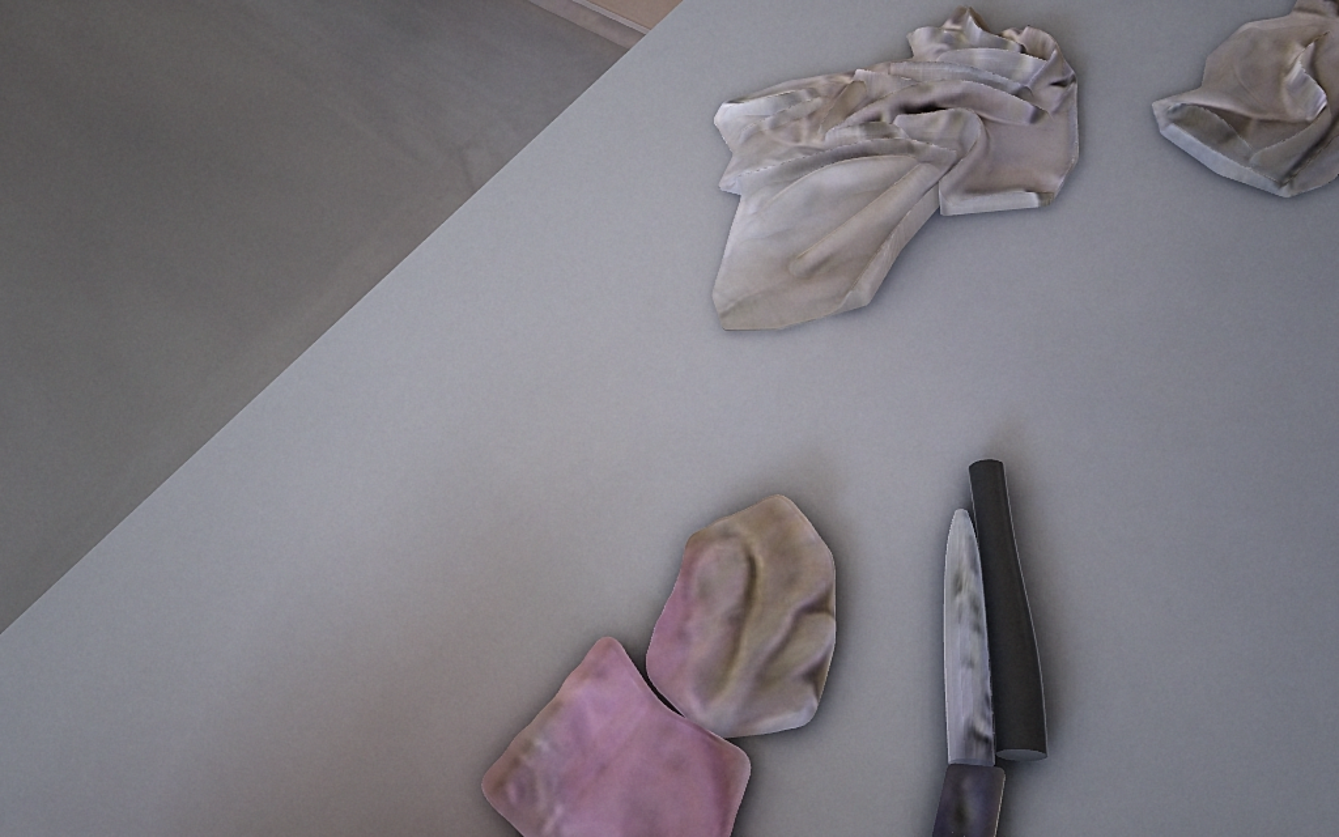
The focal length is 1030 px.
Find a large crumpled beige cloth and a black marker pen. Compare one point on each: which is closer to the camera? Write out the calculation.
Large crumpled beige cloth: at (807, 147), depth ≈ 67.6 cm
Black marker pen: at (1021, 663), depth ≈ 46.4 cm
Depths: 46.4 < 67.6
Closer to the camera: black marker pen
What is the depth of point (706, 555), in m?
0.539
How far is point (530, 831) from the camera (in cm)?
49.5
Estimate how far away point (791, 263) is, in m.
0.630
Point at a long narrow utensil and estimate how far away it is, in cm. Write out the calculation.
Pixel: (964, 650)
Opposite edges: (958, 518), (971, 764)
Size in pixels = sqrt((971 - 958)^2 + (764 - 518)^2) = 246 px
Physical size ≈ 12.0 cm
Distance = focal length * physical size / size in pixels = 1030 * 12.0 / 246 = 50.2 cm
